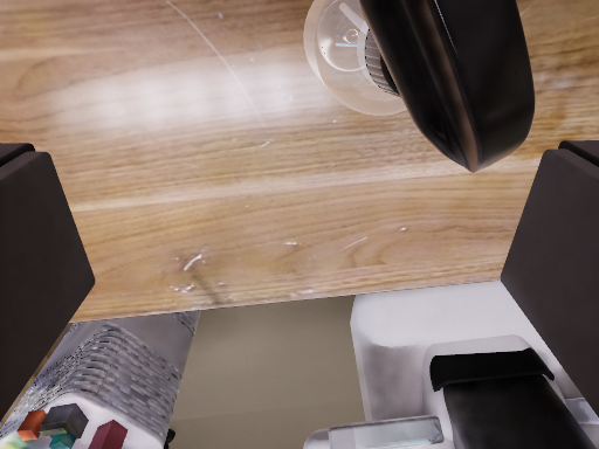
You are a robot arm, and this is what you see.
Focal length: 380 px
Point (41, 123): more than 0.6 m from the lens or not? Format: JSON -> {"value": false}
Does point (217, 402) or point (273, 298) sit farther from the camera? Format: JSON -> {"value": "point (217, 402)"}
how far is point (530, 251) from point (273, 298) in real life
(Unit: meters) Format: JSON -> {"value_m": 0.286}
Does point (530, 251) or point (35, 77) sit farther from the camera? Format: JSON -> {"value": "point (35, 77)"}
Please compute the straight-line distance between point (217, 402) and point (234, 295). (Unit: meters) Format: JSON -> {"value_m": 1.578}
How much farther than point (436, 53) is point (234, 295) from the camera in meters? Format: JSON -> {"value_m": 0.248}
